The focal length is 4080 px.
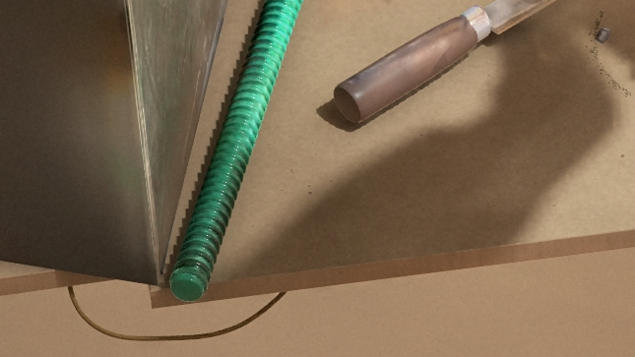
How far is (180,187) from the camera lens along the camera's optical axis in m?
2.73

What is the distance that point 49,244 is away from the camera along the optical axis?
8.749ft

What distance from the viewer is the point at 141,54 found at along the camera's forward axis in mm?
2565

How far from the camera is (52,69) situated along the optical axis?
100.66 inches

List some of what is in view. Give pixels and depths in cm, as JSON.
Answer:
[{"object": "brown cord", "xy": [165, 337], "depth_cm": 267.3}, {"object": "green ribbed hose", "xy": [281, 0], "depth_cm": 282.3}]

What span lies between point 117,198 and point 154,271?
0.214ft

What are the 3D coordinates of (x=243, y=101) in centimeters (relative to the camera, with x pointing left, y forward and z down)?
(5.0, 275.1, -5.2)

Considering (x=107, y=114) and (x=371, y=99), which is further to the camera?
(x=371, y=99)

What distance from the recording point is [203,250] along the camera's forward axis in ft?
8.71

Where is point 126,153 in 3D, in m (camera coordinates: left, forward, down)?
(0.121, 2.590, -0.016)

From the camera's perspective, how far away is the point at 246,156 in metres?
2.73

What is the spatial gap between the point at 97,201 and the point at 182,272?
72mm

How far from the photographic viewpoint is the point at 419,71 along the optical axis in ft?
9.08

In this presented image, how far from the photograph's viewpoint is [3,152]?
8.595 feet

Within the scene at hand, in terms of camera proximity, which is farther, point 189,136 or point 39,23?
point 189,136

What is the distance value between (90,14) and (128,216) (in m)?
0.17

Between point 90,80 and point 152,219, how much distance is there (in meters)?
0.12
